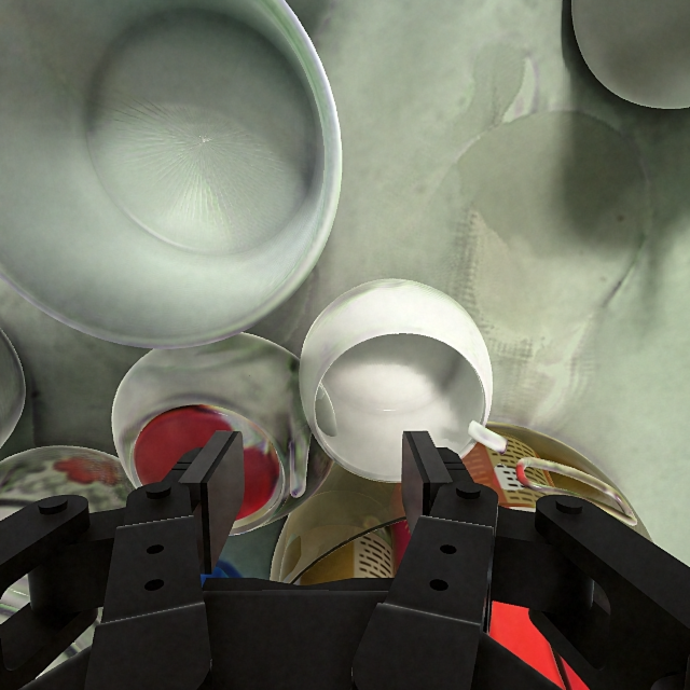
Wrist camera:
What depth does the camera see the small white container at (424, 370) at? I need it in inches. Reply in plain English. Measured from the camera, the small white container at (424, 370) is 13 inches away.
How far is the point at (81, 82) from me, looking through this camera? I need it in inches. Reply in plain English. Looking through the camera, the point at (81, 82) is about 11 inches away.
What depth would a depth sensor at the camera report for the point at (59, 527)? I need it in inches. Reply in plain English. The point at (59, 527) sits 4 inches from the camera.
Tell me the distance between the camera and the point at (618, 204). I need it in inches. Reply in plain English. Measured from the camera, the point at (618, 204) is 12 inches away.
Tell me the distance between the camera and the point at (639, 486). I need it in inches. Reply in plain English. The camera is separated from the point at (639, 486) by 15 inches.
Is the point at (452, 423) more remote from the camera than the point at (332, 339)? Yes.
